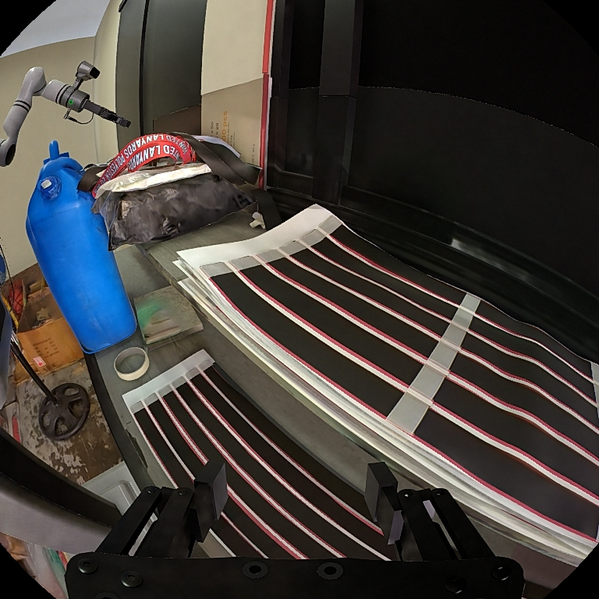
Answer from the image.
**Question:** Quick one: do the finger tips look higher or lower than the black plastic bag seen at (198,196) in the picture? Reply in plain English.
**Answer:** The finger tips are lower in the picture.

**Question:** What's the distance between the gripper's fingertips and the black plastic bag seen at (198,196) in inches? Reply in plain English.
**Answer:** approx 15.3 inches

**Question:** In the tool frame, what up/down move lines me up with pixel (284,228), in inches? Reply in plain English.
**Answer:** Move the gripper 7.6 inches up.

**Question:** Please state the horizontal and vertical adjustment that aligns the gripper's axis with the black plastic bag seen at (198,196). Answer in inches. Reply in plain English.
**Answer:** Go 6.0 inches left and 10.2 inches up.

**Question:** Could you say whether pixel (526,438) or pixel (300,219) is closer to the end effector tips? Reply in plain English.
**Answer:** closer: pixel (526,438)

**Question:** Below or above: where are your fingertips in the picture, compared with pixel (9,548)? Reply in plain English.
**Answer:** In the picture, the fingertips are above pixel (9,548).

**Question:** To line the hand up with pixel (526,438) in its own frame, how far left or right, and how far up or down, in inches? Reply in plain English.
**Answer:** Move the gripper 5.8 inches right and 0.5 inches down.

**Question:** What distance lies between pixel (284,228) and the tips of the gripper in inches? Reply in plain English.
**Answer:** Roughly 11.7 inches.

